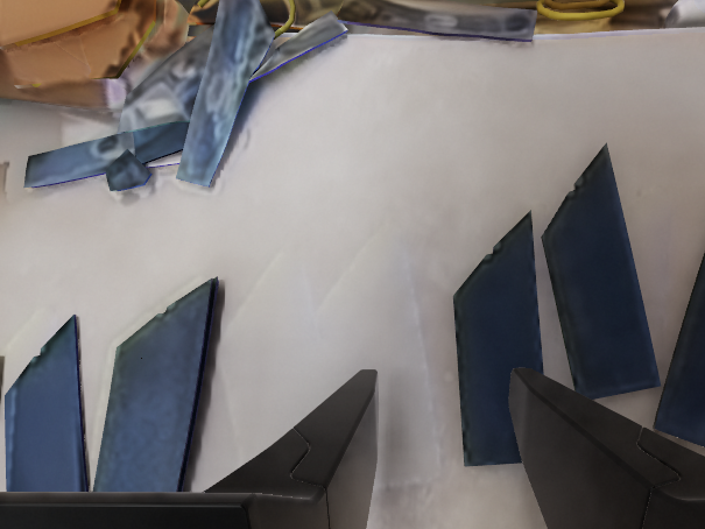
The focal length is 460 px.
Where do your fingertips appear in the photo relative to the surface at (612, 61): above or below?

Below.

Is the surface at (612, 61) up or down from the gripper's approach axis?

up

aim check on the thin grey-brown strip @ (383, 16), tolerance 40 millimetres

No.

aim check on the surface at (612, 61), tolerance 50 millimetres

No.

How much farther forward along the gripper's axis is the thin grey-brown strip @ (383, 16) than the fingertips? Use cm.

6.0

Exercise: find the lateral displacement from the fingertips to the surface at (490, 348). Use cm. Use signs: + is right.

1.4

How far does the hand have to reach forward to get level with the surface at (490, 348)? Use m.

0.018

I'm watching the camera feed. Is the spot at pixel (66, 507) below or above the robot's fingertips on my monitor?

Below.

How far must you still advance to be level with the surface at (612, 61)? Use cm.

5.5

